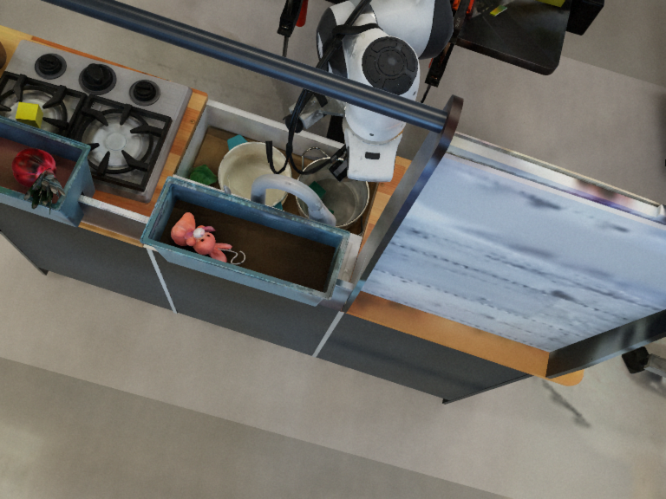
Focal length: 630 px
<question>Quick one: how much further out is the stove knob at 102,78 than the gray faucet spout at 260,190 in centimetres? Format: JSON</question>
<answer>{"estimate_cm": 19.7}</answer>
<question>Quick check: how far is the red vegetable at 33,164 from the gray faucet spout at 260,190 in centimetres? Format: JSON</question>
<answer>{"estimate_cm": 29.5}</answer>
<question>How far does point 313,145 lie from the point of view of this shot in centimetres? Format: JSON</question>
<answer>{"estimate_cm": 111.5}</answer>
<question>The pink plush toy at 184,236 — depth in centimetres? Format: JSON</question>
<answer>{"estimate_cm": 82.9}</answer>
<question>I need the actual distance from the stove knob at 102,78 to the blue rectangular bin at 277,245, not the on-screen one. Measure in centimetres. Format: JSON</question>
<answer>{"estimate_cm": 43.7}</answer>
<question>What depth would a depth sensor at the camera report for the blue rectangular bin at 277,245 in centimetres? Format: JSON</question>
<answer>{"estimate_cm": 87.5}</answer>
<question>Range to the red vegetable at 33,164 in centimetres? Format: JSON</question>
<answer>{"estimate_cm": 81.9}</answer>
